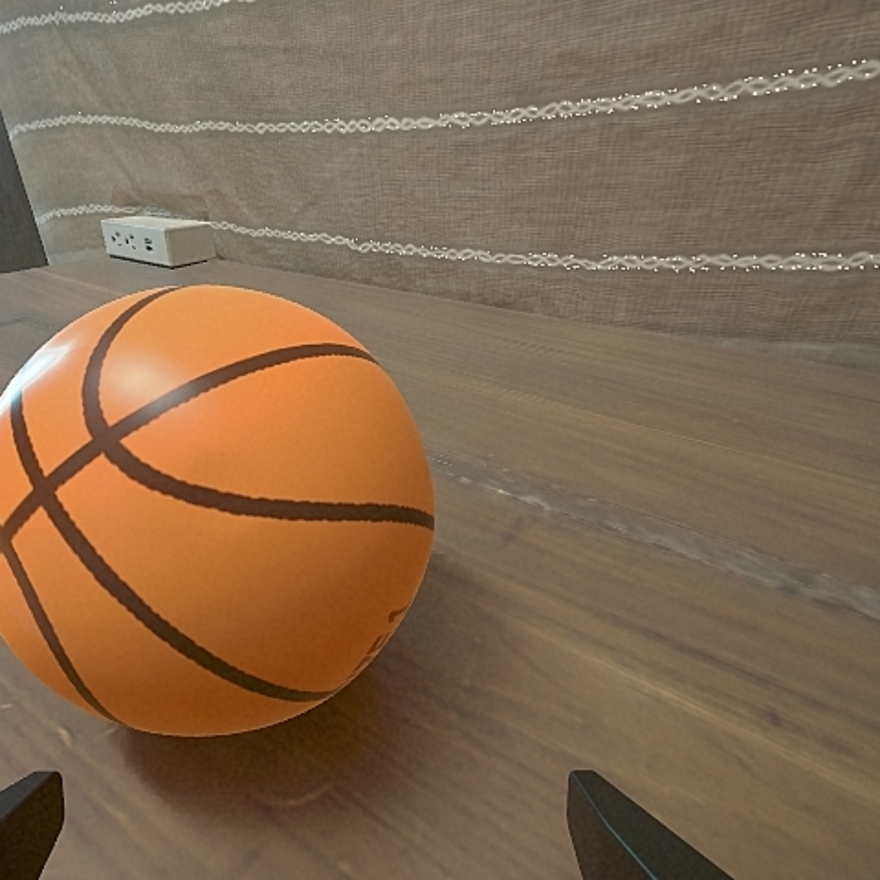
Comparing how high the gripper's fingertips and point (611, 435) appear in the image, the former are lower.
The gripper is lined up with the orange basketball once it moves 0.015 m to the left and 0.043 m up.
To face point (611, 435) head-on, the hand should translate 0.139 m to the right and 0.038 m up.
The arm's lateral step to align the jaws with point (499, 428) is 0.080 m to the right.
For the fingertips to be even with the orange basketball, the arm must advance 0.015 m.
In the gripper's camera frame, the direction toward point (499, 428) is up.
